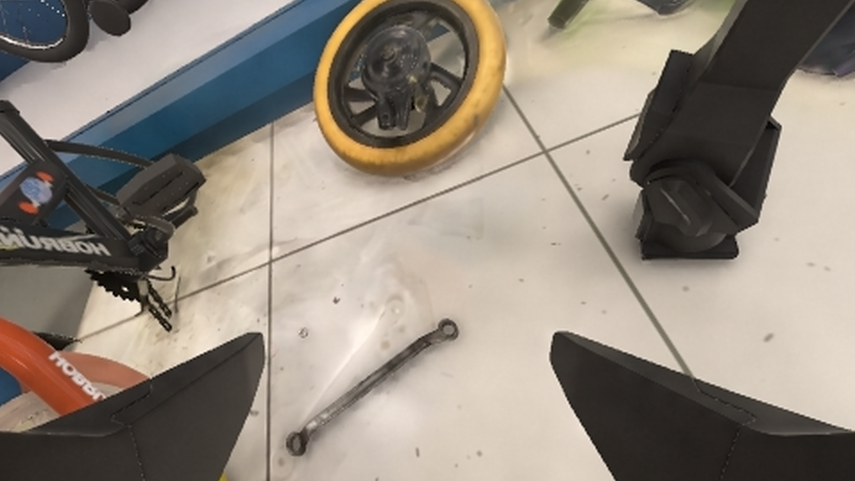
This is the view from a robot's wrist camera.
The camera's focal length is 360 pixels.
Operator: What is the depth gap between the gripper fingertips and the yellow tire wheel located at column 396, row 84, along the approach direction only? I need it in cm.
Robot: about 40.4 centimeters
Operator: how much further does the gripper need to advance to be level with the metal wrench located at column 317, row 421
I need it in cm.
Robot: about 19.7 centimeters
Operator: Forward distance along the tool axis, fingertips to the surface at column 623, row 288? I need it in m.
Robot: about 0.207 meters
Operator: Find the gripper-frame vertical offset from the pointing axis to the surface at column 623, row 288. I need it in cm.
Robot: down 6.0 centimeters
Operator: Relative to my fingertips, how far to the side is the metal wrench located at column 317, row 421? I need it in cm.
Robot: left 6.9 centimeters
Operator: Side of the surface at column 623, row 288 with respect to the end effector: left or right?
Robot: right
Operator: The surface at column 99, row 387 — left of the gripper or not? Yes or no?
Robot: yes
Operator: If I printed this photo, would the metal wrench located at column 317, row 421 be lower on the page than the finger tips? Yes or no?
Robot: yes
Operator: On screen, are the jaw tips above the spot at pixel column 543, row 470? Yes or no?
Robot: yes
